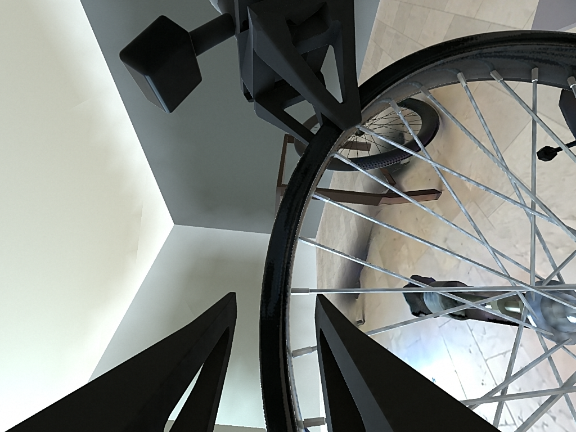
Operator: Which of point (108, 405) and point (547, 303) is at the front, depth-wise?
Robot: Between point (108, 405) and point (547, 303), the one closer to the camera is point (108, 405).
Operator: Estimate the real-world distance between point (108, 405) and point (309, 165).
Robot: distance from point (108, 405) to point (309, 165) is roughly 12.8 cm
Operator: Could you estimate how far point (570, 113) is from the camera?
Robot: From where the picture was taken, point (570, 113) is about 24.8 cm away.
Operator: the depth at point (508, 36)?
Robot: In camera coordinates, point (508, 36) has a depth of 17.7 cm.
